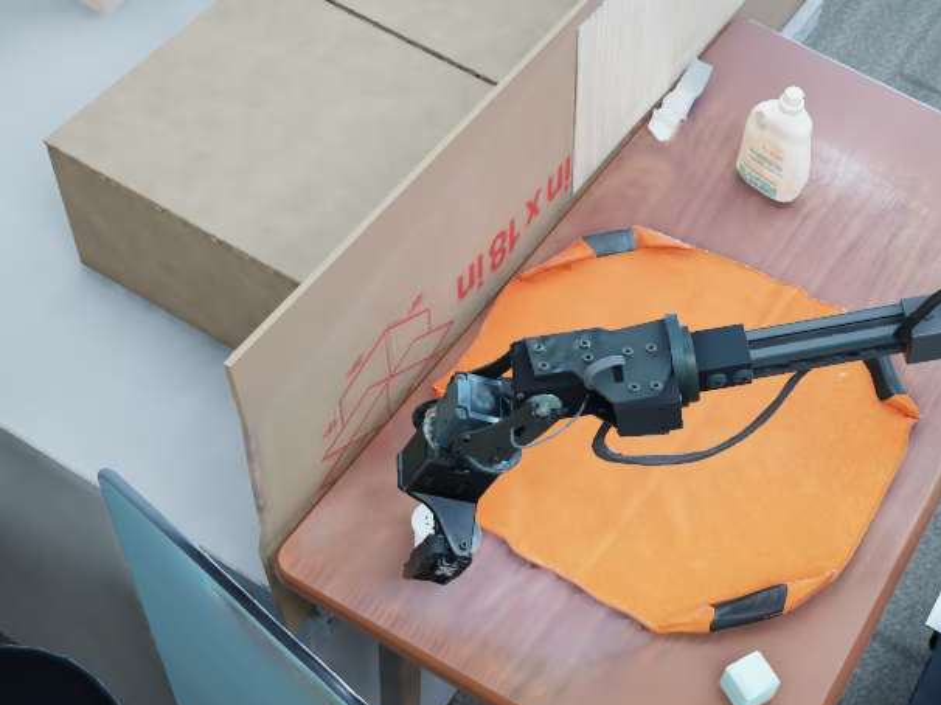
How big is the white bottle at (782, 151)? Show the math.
Real size ~ 5.5 cm
Endpoints: (742, 141), (810, 158)
Apparent size = sqrt((810 - 742)**2 + (158 - 141)**2) = 70 px
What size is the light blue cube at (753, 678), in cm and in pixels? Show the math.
Real size ~ 3.2 cm
Endpoints: (728, 696), (771, 667)
Apparent size = sqrt((771 - 728)**2 + (696 - 667)**2) = 52 px
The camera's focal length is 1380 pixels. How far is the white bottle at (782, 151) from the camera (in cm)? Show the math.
Distance from the camera = focal length * real size / apparent size = 1380 * 5.5 / 70 = 108.4 cm
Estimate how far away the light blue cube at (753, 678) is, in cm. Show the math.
Distance from the camera = focal length * real size / apparent size = 1380 * 3.2 / 52 = 84.9 cm
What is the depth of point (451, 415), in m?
0.730
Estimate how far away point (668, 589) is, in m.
0.880
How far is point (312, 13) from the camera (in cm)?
111.0
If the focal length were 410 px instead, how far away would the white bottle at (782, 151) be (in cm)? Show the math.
Distance from the camera = focal length * real size / apparent size = 410 * 5.5 / 70 = 32.2 cm
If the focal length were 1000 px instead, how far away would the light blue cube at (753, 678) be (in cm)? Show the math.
Distance from the camera = focal length * real size / apparent size = 1000 * 3.2 / 52 = 61.5 cm
